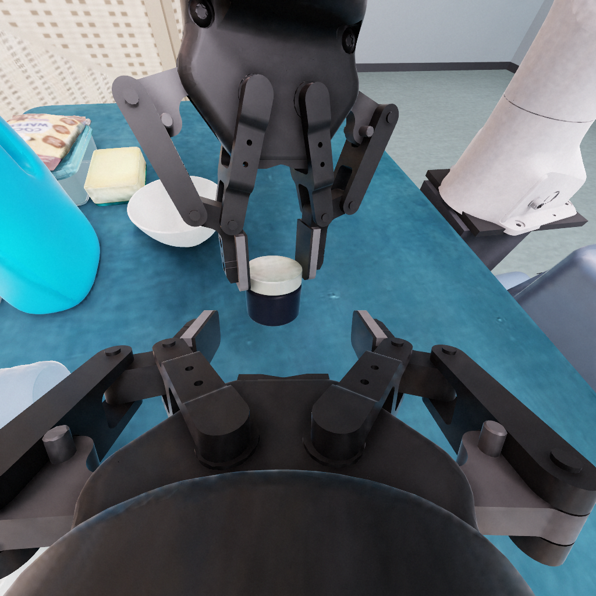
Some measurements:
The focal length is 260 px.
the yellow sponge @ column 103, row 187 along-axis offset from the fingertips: 26.6 centimeters
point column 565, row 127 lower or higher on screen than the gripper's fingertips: higher
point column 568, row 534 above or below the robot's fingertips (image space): below
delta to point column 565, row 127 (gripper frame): 33.4 centimeters to the right, 15.8 centimeters up and 21.0 centimeters forward
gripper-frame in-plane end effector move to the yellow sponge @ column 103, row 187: 26.1 centimeters to the left and 9.6 centimeters up
